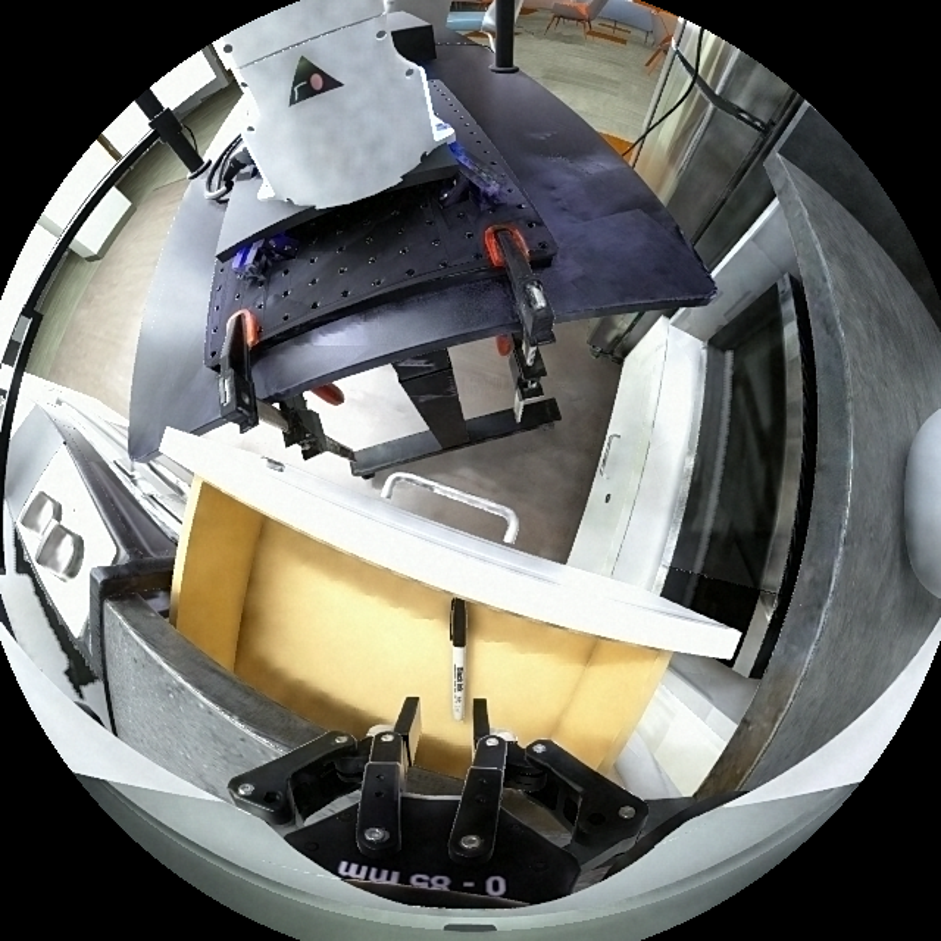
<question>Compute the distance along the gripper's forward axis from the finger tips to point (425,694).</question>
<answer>Around 14.9 cm.</answer>
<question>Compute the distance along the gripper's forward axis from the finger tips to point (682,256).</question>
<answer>Around 3.9 cm.</answer>
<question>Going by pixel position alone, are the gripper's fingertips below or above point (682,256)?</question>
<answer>Below.</answer>
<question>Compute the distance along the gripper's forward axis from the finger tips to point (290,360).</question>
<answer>Around 5.3 cm.</answer>
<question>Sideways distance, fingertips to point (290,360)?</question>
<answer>Left 12.5 cm.</answer>
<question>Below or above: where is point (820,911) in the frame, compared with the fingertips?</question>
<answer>Below.</answer>
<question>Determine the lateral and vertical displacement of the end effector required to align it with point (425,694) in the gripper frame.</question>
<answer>Left 3.2 cm, then down 7.7 cm.</answer>
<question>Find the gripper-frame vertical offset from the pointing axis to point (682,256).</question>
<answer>Up 32.8 cm.</answer>
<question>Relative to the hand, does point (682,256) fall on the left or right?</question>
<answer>Right.</answer>
